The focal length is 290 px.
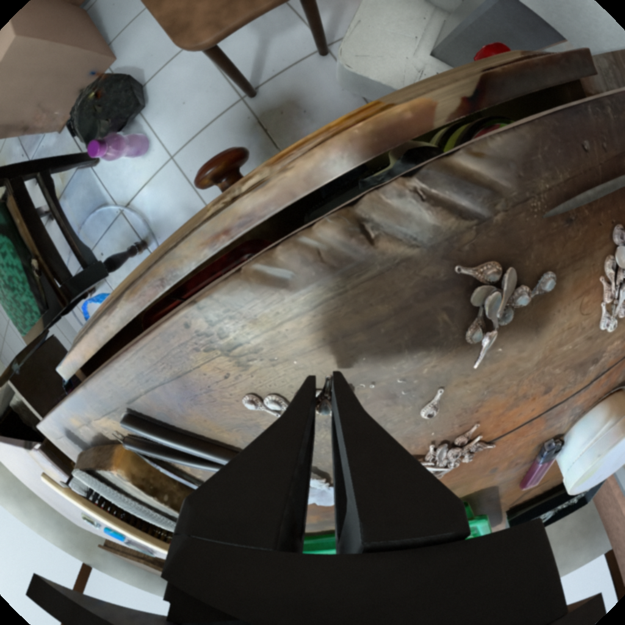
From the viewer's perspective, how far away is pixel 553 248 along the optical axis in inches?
3.87

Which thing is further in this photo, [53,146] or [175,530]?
[53,146]

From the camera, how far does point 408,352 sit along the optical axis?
13.0 centimetres

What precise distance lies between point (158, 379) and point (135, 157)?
37.28 inches

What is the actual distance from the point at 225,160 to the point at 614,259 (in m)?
0.245

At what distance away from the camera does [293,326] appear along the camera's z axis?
0.127 metres

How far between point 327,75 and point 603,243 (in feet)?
2.856

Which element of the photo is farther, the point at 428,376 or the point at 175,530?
the point at 428,376

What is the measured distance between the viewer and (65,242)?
37.24 inches

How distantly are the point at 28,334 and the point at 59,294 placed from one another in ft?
1.116

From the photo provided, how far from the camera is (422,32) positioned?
39.5 centimetres

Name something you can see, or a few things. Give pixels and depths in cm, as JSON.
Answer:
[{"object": "metal file", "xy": [589, 197], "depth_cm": 7.9}, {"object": "black handled snips", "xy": [202, 451], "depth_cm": 16.8}, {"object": "black bag", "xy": [107, 108], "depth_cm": 58.9}]

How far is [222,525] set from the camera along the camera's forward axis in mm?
38

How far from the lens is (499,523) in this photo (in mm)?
273

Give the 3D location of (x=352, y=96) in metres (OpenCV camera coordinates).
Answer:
(0.117, -0.632, 0.682)

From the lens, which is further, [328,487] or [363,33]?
[363,33]

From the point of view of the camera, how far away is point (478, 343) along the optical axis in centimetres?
12.5

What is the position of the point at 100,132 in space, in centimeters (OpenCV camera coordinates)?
(-70.8, -60.2, 65.2)
